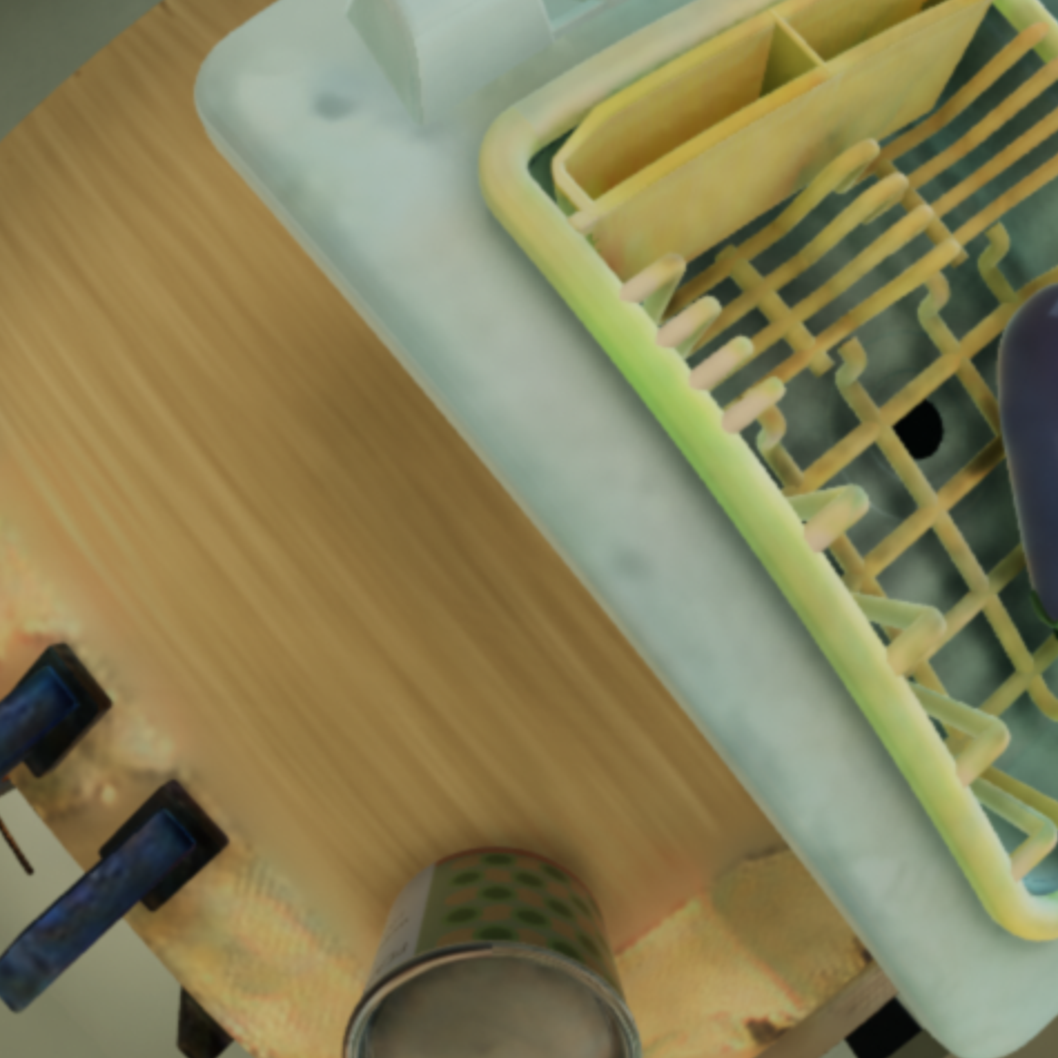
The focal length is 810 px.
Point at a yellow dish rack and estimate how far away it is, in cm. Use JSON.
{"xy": [794, 116], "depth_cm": 11.6}
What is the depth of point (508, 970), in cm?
15.9
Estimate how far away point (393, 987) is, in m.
0.152
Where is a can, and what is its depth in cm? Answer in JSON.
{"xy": [488, 894], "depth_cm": 17.8}
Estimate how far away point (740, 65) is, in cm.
11.6
